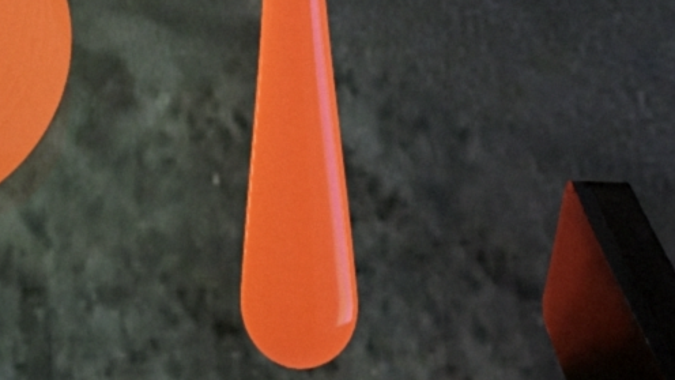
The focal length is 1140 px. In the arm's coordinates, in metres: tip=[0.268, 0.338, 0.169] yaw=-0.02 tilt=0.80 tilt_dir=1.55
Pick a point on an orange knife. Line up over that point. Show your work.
Orange knife: at (291, 100)
Where the gripper would land: (198, 242)
Error right in the picture ~ 0.018 m
Error up in the picture ~ 0.028 m
Picture right, in the arm's axes = (cos(yaw), sin(yaw)) = (cos(-0.02), sin(-0.02)) = (1.000, -0.020)
Picture up, in the arm's axes = (-sin(yaw), cos(yaw)) = (0.020, 1.000)
Move = error right * picture right + error up * picture up = 0.018 * (1.000, -0.020) + 0.028 * (0.020, 1.000) = (0.019, 0.028) m
New position = tip + move = (0.268, 0.338) + (0.019, 0.028) = (0.287, 0.366) m
Length of the move = sqrt(0.019**2 + 0.028**2) = 0.034 m
Lined up to begin with (within 0.02 m)? 0.034 >= 0.02, so no
